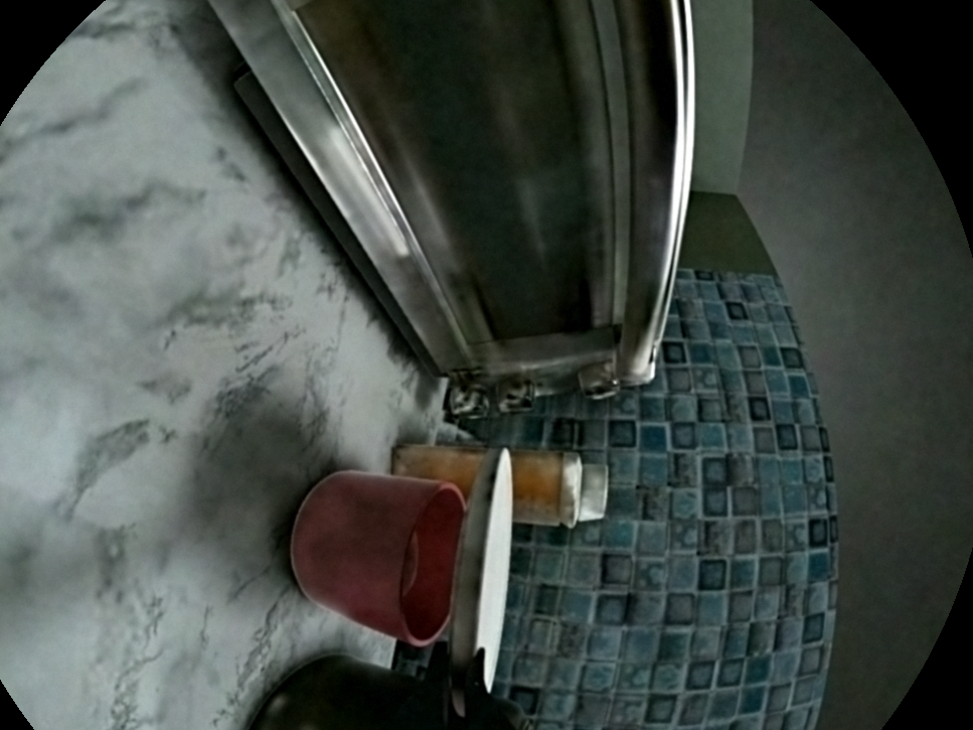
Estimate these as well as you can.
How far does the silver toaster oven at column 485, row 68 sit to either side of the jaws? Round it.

1 cm to the right

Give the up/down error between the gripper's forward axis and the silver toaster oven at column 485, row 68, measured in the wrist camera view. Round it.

21 cm up

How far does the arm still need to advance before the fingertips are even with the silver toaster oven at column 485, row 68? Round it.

3 cm

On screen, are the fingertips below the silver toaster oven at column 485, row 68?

yes

